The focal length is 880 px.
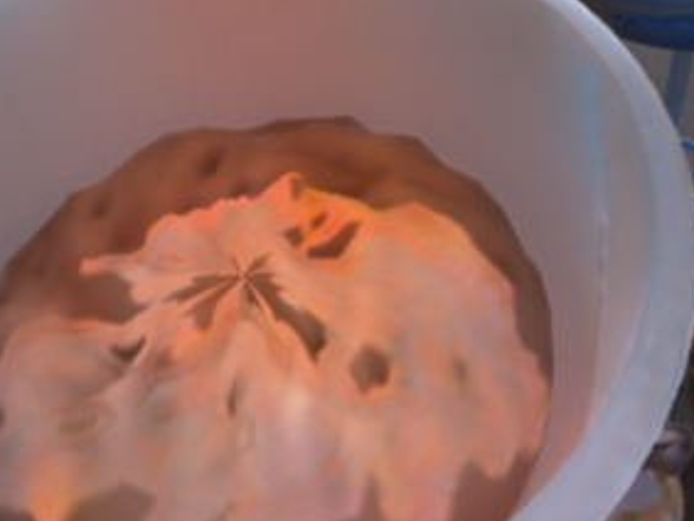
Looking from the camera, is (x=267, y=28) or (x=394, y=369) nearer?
(x=394, y=369)

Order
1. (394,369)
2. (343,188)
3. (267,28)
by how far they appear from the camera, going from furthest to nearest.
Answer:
1. (267,28)
2. (343,188)
3. (394,369)

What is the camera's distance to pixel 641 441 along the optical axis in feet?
0.545

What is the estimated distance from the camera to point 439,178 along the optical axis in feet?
0.990

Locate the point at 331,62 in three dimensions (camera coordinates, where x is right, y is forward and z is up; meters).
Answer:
(-0.005, 0.347, 0.076)

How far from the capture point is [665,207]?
0.205m

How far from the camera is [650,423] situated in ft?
0.552

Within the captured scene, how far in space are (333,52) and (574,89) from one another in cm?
11.3

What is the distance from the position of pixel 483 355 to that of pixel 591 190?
0.199 ft

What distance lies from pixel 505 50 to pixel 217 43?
116 millimetres

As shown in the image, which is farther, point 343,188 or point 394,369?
point 343,188

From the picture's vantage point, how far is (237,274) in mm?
269

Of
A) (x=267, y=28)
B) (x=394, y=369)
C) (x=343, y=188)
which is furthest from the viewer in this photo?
(x=267, y=28)

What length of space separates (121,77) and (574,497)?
0.249m

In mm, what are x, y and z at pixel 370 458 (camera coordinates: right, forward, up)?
(6, 228, -51)

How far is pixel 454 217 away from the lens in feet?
0.931

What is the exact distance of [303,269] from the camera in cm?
27.1

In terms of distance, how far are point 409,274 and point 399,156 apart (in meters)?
0.062

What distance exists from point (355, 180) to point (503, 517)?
5.04 inches

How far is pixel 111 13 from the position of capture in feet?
1.085

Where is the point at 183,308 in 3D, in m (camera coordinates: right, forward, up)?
(-0.046, 0.260, -0.014)

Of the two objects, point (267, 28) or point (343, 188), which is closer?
point (343, 188)

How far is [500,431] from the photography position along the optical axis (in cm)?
24.0
